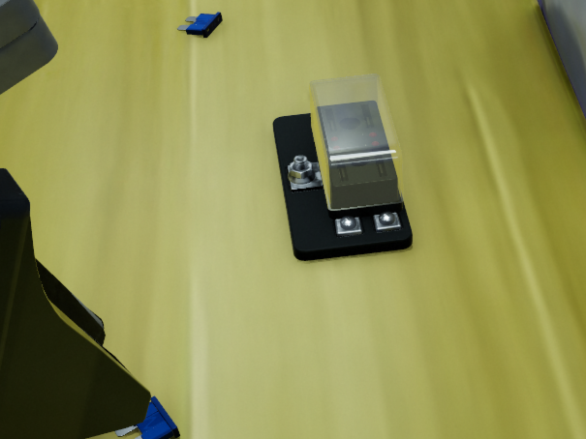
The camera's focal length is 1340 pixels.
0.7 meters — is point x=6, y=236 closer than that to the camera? yes
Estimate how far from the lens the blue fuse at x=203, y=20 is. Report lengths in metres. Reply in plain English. Its depth is about 0.715 meters.
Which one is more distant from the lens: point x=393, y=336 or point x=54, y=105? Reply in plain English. It would be point x=54, y=105.
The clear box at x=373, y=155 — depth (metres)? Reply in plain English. It's roughly 0.555 meters from the lens.
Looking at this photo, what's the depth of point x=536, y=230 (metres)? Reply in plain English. Point x=536, y=230 sits about 0.567 meters away.
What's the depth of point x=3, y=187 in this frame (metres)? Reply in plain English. Estimated at 0.365 meters.
